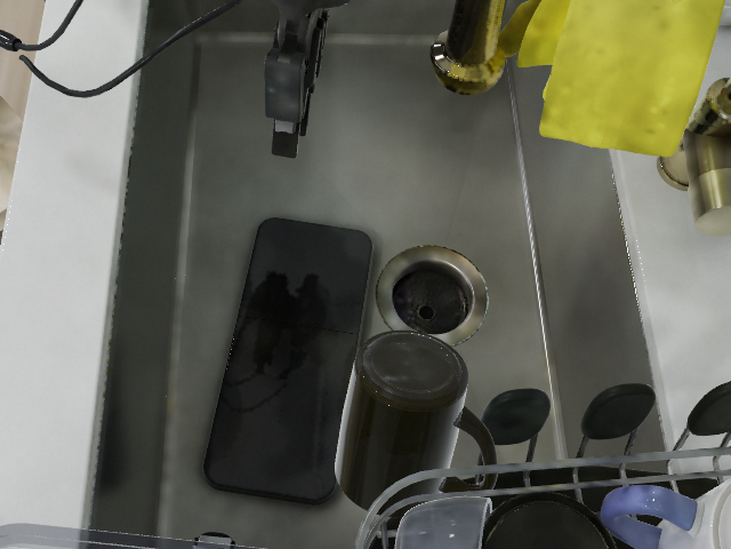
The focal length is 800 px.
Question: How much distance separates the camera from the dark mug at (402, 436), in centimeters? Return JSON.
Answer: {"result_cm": 43.1}

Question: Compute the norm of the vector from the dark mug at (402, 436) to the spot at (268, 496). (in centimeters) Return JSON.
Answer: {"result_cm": 37.2}

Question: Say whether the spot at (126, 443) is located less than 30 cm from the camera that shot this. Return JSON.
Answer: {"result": false}

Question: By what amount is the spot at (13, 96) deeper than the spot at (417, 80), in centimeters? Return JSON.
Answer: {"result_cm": 78.2}

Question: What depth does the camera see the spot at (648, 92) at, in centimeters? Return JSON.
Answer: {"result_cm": 51.4}

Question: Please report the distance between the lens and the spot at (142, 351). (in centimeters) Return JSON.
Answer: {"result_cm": 69.2}

